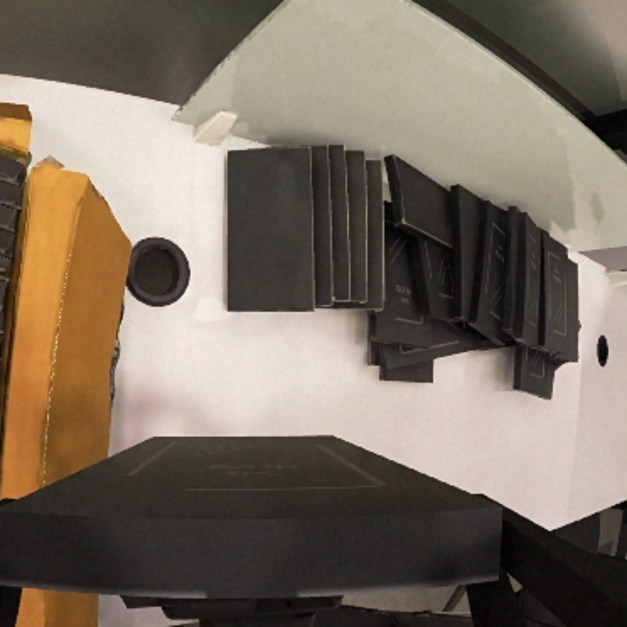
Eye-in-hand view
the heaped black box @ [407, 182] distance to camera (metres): 0.633
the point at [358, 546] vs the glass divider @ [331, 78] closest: point at [358, 546]
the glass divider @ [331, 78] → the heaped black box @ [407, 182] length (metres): 0.207
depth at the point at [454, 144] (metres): 0.581
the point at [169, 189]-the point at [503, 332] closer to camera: point at [169, 189]
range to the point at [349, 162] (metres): 0.619
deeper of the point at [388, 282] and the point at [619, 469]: point at [619, 469]
